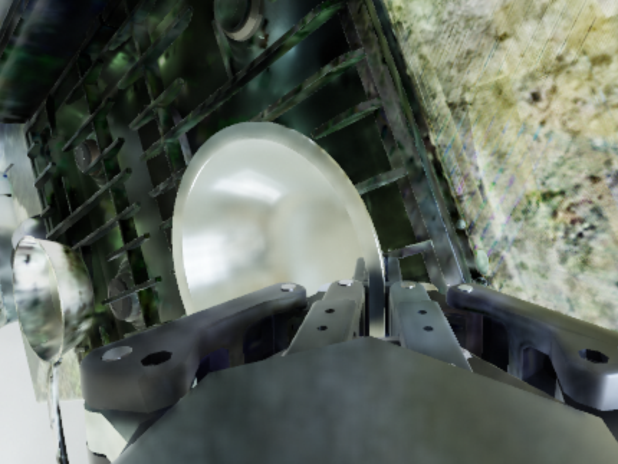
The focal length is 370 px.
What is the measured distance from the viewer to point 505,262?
0.249 meters

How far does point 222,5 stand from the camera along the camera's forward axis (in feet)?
1.333

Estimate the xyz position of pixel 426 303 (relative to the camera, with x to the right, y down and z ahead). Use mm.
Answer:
(33, 19, 96)

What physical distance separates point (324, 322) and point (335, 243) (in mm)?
124

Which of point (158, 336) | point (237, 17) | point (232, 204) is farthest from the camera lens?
point (237, 17)

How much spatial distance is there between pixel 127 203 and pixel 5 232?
0.554 metres

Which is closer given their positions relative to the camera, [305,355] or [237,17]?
[305,355]

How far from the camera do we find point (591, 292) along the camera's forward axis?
21.4 cm

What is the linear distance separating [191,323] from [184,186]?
126mm

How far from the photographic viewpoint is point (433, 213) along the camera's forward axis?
25.8 cm

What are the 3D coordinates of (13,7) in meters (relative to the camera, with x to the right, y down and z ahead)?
(-0.354, -0.285, 0.519)

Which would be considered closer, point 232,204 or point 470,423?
point 470,423

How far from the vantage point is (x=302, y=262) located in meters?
0.234

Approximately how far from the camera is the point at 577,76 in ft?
0.647

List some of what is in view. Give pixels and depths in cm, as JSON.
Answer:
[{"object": "stove grate", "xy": [431, 232], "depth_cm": 26.1}, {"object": "silver pan", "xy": [69, 292], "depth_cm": 61.5}]

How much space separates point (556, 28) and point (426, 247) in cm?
17.1

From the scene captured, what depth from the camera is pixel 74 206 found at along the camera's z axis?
0.680 meters

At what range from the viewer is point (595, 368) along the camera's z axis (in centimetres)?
6.7
